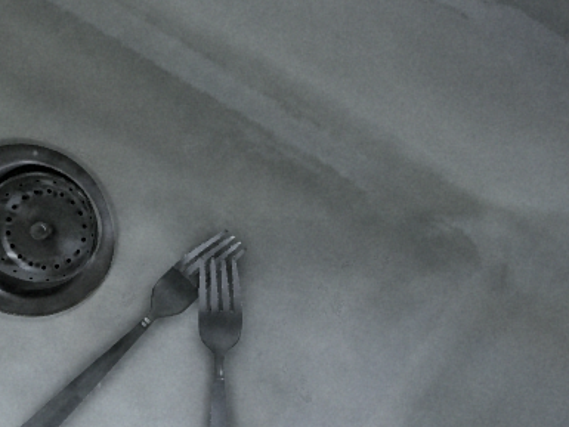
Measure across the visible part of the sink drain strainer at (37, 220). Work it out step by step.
Actual size ≈ 7.8 cm
Edge pixels: (37, 171), (37, 281)
Size in pixels = 281 − 171 = 110 px
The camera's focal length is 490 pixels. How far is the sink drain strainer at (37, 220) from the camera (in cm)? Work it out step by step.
Distance = focal length × actual size ÷ size in pixels = 490 × 7.8 ÷ 110 = 34.7 cm
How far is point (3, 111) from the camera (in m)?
0.297
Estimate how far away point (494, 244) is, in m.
0.274
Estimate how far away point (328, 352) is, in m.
0.315
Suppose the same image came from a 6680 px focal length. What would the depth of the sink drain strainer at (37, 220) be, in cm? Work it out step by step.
Distance = focal length × actual size ÷ size in pixels = 6680 × 7.8 ÷ 110 = 473.7 cm
